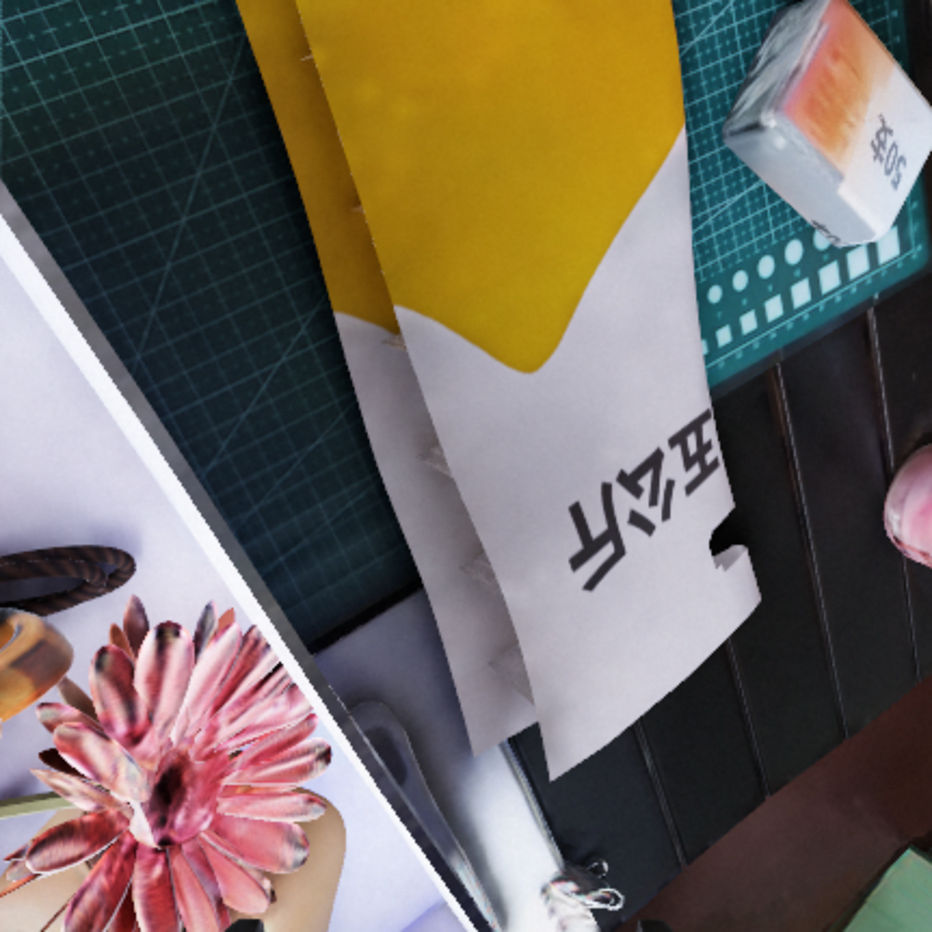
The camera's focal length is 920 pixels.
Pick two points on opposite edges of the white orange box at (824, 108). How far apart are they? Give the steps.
True size ≈ 8.0 cm
Edges: (759, 47), (910, 188)
Size in the image = √((910 − 759)² + (188 − 47)²) = 207 px
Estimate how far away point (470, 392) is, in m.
0.29
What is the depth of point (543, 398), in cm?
30.8
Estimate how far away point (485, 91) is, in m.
0.27
